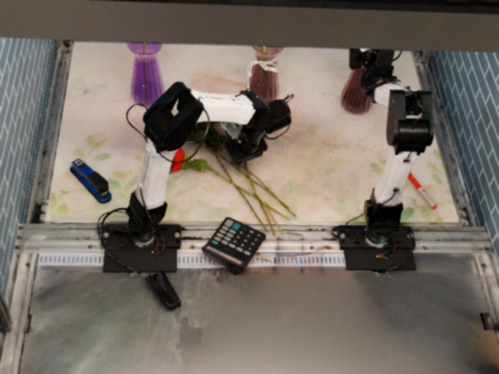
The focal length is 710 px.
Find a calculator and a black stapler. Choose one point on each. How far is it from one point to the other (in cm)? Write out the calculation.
Calculator: at (227, 248), depth ~ 178.9 cm
Black stapler: at (169, 300), depth ~ 168.4 cm
Gap in the image plane ~ 17.6 cm
Depth gap = 178.9 - 168.4 = 10.5 cm
Distance = sqrt(gap in the image plane**2 + depth gap**2) = sqrt(17.6**2 + 10.5**2) = 20.5 cm
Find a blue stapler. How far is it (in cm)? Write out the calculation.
Position in the image: (90, 183)
Edges: (72, 161), (110, 199)
Apparent span = sqrt((110 - 72)**2 + (199 - 161)**2) = 54 px
Actual span ~ 15.3 cm
Depth = focal length * actual span / apparent span = 710 * 15.3 / 54 = 201.2 cm
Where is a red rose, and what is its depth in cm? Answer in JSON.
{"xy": [187, 165], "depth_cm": 195.3}
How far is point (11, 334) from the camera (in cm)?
163.1
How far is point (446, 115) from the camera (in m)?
2.241
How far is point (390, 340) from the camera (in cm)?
169.1
